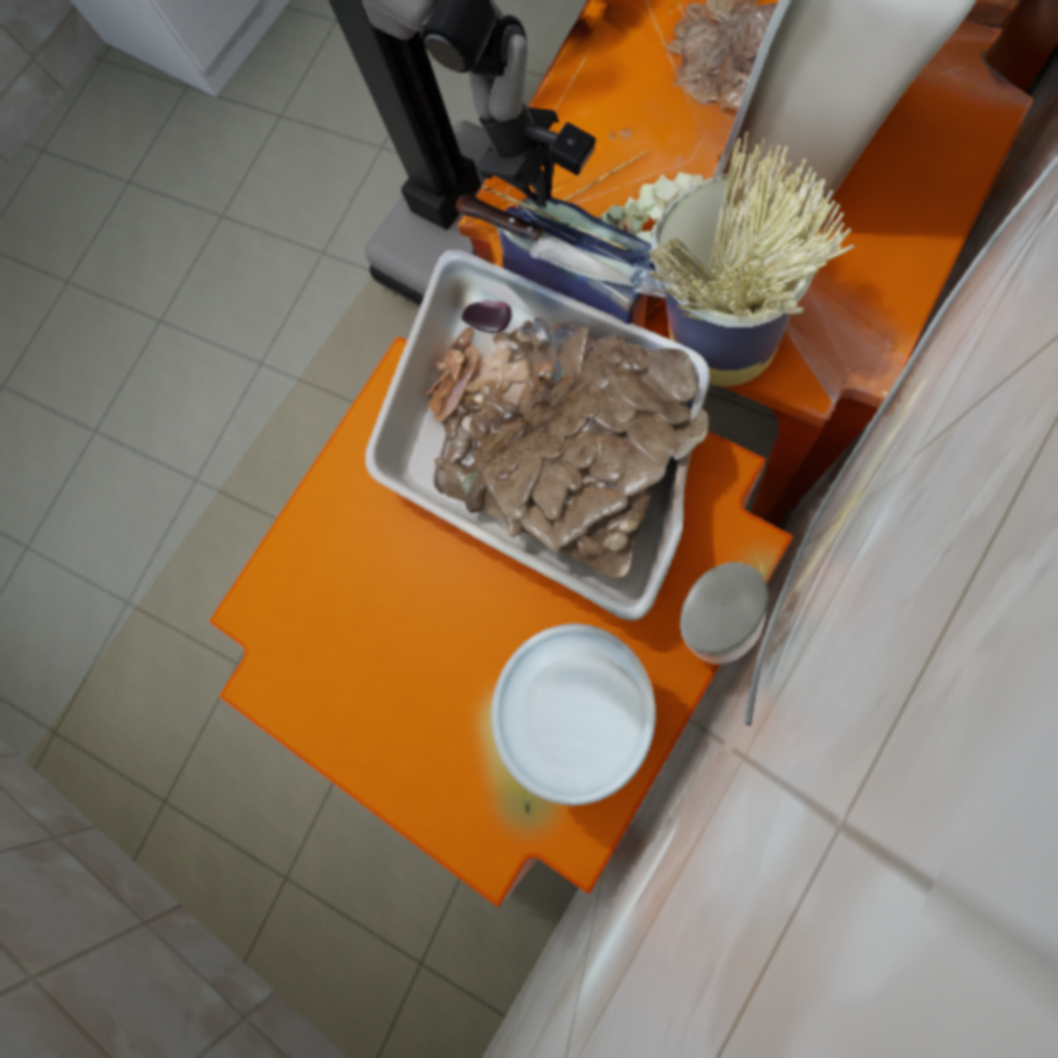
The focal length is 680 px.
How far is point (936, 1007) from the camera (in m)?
0.181
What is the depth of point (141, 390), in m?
2.011
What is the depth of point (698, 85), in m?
1.097
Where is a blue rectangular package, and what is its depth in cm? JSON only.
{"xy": [571, 212], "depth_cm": 95.7}
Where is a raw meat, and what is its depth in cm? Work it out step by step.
Location: (590, 481)
Opposite edges: (513, 537), (624, 342)
Size in the image = sqrt((624 - 513)^2 + (537 - 342)^2) = 224 px
Physical size: about 30.3 cm
Distance from the camera = focal length * physical size / size in the image = 680 * 30.3 / 224 = 92.0 cm
